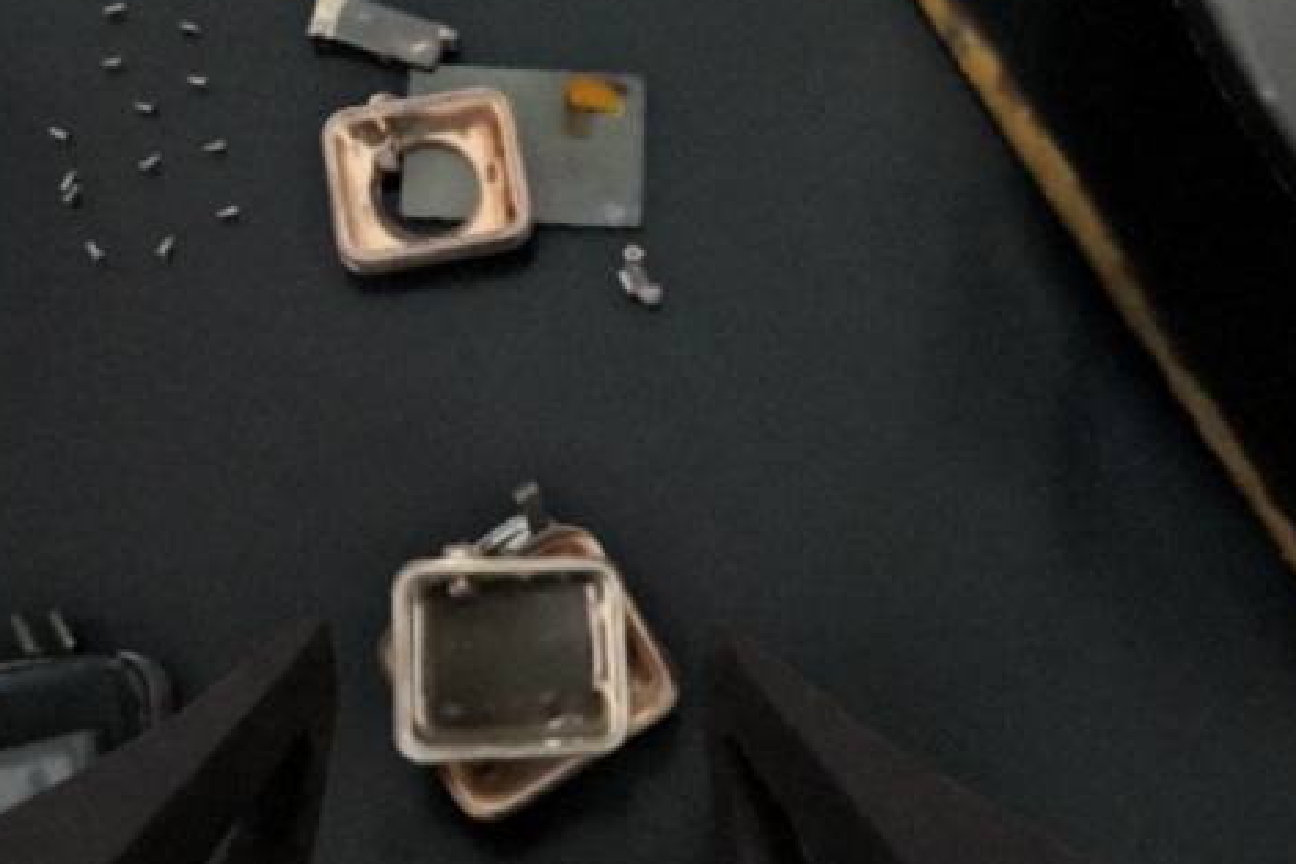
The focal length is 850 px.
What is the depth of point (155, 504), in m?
0.17
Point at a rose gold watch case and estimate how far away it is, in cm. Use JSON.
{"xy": [350, 141], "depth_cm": 17.5}
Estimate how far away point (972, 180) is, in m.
0.18
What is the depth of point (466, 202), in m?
0.17
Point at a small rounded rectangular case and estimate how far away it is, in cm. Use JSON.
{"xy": [31, 639], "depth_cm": 15.4}
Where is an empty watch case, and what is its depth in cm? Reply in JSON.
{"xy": [543, 636], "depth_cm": 14.4}
